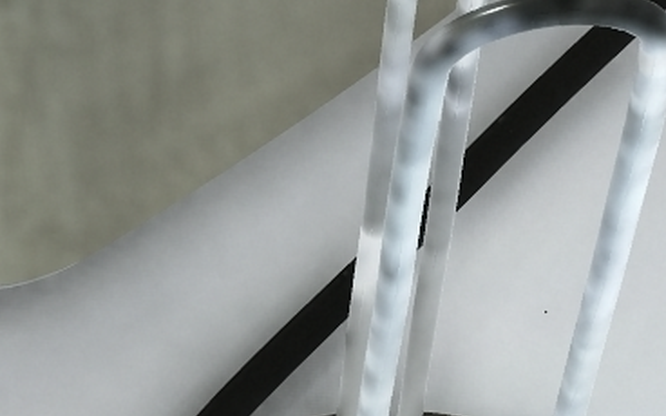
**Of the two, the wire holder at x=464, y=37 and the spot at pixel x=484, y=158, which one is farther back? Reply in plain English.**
Of the wire holder at x=464, y=37 and the spot at pixel x=484, y=158, the one farther from the camera is the spot at pixel x=484, y=158.

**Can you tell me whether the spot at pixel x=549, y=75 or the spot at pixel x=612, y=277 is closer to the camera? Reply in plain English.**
Comparing how far the spot at pixel x=549, y=75 and the spot at pixel x=612, y=277 are from the camera, the nearer is the spot at pixel x=612, y=277.

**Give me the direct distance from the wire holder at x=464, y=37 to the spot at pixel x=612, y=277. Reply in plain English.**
Between the wire holder at x=464, y=37 and the spot at pixel x=612, y=277, the distance is 0.081 meters.

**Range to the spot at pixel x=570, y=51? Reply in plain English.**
The spot at pixel x=570, y=51 has a depth from the camera of 0.858 meters.

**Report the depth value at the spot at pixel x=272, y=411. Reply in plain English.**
Seen from the camera, the spot at pixel x=272, y=411 lies at a depth of 0.832 meters.

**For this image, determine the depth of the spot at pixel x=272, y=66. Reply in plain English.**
The z-distance from the camera to the spot at pixel x=272, y=66 is 0.810 meters.

